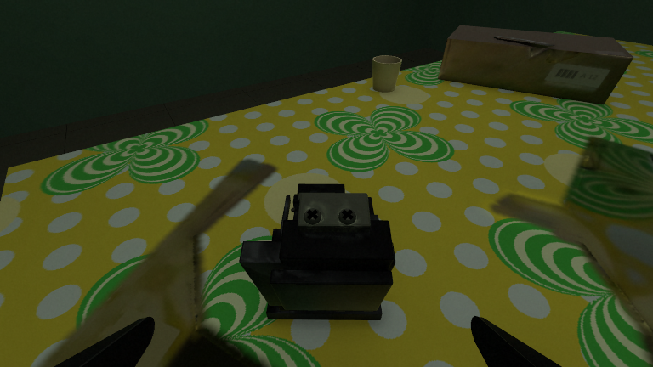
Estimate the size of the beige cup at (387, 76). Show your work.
Physical span ≈ 6.8 cm
Opposite edges: (387, 55), (387, 92)
Span in pixels = 92 - 55 = 37 px
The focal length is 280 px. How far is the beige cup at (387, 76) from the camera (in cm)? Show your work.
Distance from the camera = focal length × physical span / span in pixels = 280 × 6.8 / 37 = 51.5 cm
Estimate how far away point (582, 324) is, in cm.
18.7
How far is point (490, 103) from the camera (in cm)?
46.7
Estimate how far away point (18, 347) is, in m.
0.177
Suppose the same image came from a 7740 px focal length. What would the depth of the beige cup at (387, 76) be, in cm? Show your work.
Distance from the camera = focal length × physical span / span in pixels = 7740 × 6.8 / 37 = 1422.5 cm
